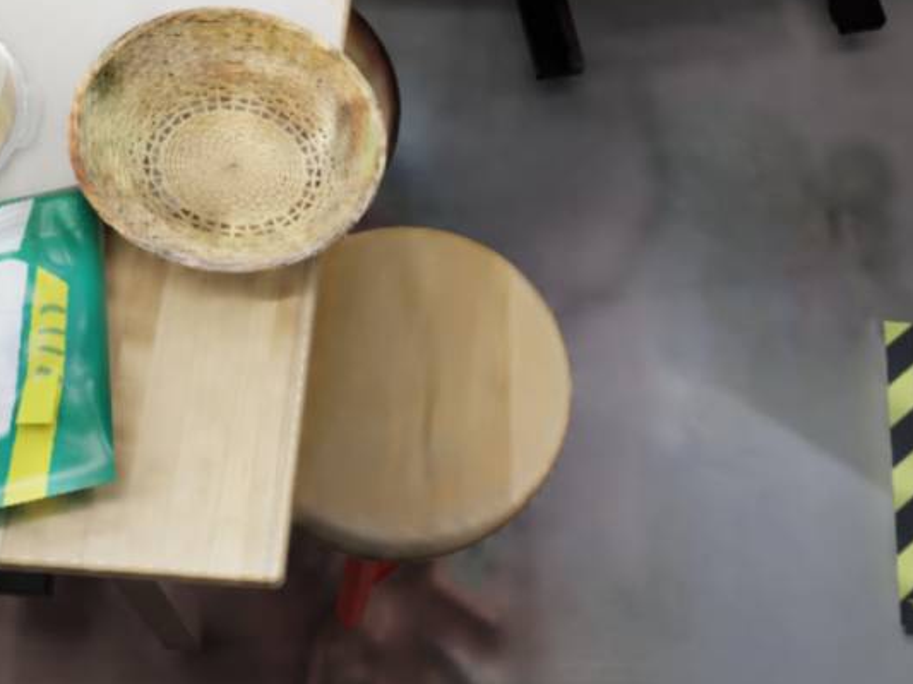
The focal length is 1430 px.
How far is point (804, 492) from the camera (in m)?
2.052
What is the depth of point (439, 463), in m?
1.344
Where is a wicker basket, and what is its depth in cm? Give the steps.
Pixel: (96, 162)
Endpoints: (72, 100), (381, 178)
Size in pixels = √((381 - 72)² + (178 - 100)²) = 319 px
Real size ≈ 22.6 cm
Distance = focal length · real size / size in pixels = 1430 · 22.6 / 319 = 101.3 cm
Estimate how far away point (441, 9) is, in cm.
224.7
